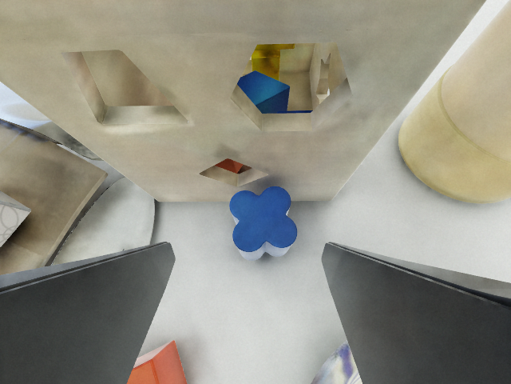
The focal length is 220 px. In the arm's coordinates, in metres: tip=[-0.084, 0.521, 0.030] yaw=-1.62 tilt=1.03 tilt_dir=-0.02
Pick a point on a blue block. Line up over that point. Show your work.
Blue block: at (268, 221)
Spot straight below the gripper: (254, 262)
Error right in the picture ≈ 0.010 m
Error up in the picture ≈ 0.019 m
Picture right, in the arm's axes = (cos(yaw), sin(yaw)) = (cos(-1.62), sin(-1.62)) = (-0.049, -0.999)
Picture up, in the arm's axes = (-sin(yaw), cos(yaw)) = (0.999, -0.049)
Move = error right × picture right + error up × picture up = 0.010 × (-0.049, -0.999) + 0.019 × (0.999, -0.049) = (0.018, -0.011) m
New position = tip + move = (-0.084, 0.521) + (0.018, -0.011) = (-0.066, 0.510) m
Distance to move = √(0.018² + (-0.011)²) = 0.021 m
Lined up already (within 0.02 m)? 0.021 ≥ 0.02, so no
